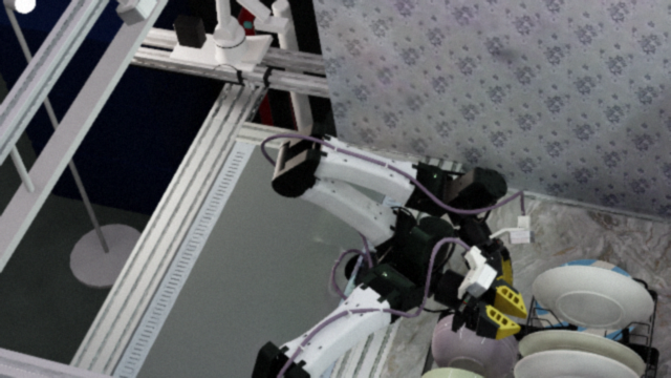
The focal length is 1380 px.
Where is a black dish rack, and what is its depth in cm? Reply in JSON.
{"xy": [652, 352], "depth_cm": 246.6}
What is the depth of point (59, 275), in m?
3.855
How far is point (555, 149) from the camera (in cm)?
276.7
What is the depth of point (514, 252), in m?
2.728
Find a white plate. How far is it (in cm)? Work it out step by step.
Pixel: (608, 299)
Edge pixels: (532, 287), (653, 307)
Apparent size = √((653 − 532)² + (307 − 287)²) = 123 px
Actual size ≈ 19.6 cm
Depth = focal length × actual size / apparent size = 1380 × 19.6 / 123 = 219.9 cm
